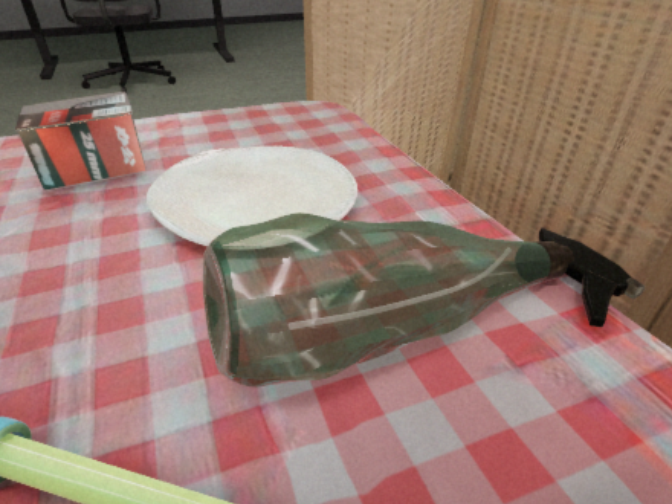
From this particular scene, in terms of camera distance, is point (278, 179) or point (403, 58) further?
point (403, 58)

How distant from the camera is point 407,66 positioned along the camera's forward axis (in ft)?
3.15

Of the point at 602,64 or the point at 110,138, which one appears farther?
the point at 602,64

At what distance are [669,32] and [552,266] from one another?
0.34 meters

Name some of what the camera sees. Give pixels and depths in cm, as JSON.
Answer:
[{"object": "box", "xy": [92, 156], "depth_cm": 45.5}, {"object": "green spray bottle", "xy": [339, 287], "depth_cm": 21.7}]

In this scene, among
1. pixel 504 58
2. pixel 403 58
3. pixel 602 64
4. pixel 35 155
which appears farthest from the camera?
pixel 403 58

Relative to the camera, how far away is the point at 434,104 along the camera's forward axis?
0.94m

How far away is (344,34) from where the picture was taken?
42.04 inches

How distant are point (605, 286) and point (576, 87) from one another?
0.40m

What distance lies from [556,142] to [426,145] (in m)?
0.38

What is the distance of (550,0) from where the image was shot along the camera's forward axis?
2.049 feet

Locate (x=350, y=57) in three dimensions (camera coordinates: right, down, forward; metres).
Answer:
(0.035, -0.482, 1.080)

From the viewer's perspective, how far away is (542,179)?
685 millimetres

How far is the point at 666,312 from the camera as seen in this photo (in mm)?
494

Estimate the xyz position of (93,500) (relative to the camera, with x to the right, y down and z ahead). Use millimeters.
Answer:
(-107, 110, 197)

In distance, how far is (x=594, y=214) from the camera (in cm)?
59.2

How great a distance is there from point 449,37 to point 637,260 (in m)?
0.56

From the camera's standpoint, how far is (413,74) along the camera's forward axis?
956mm
